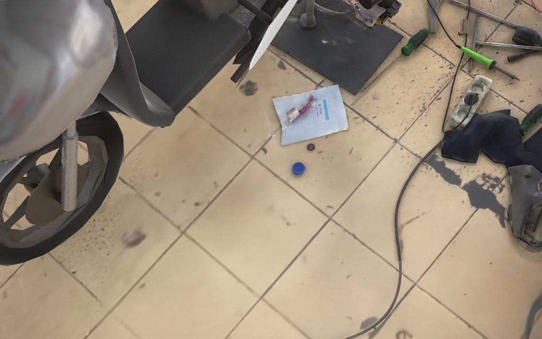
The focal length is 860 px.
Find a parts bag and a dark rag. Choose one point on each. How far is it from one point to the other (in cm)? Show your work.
Parts bag: at (301, 118), depth: about 251.1 cm
Dark rag: at (494, 139), depth: about 238.9 cm
Offset across the image: about 53.8 cm
Depth offset = 251.1 - 238.9 = 12.2 cm
Distance = sqrt(offset across the image^2 + depth offset^2) = sqrt(53.8^2 + 12.2^2) = 55.2 cm
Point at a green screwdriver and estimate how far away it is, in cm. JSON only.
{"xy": [527, 120], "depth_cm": 239.7}
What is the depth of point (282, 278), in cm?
234.6
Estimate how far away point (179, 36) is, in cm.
231.4
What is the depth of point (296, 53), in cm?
259.6
